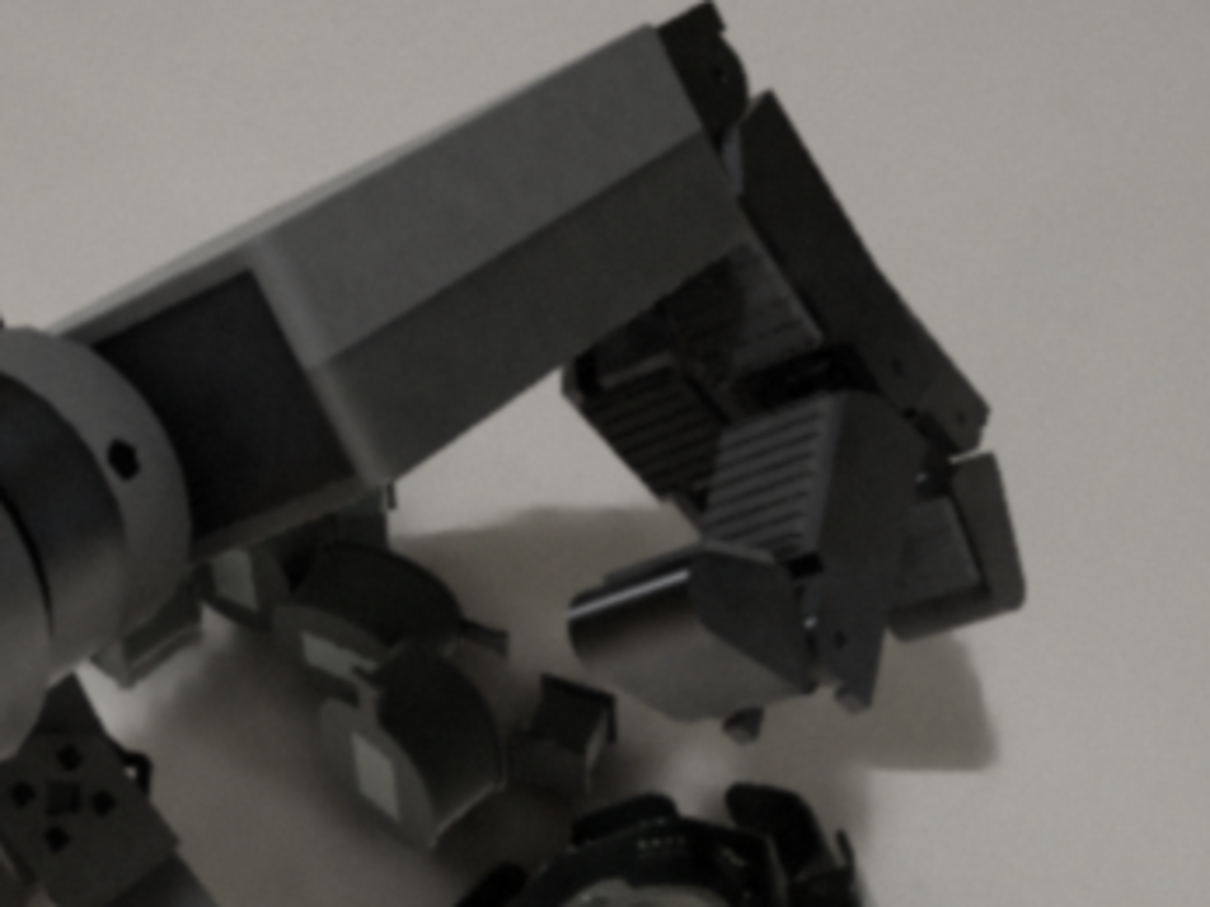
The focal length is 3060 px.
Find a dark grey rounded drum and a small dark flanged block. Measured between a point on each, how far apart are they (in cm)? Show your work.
Dark grey rounded drum: pixel (420, 716), depth ≈ 57.6 cm
Small dark flanged block: pixel (570, 709), depth ≈ 60.4 cm
Offset in the image plane ≈ 2.9 cm
Depth offset = 60.4 − 57.6 = 2.8 cm
Total distance = √(offset in the image plane² + depth offset²) = √(2.9² + 2.8²) = 4.0 cm
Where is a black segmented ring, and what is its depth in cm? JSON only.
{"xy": [744, 891], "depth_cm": 54.3}
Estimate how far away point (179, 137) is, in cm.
73.4
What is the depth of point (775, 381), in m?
0.48
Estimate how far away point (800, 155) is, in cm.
46.4
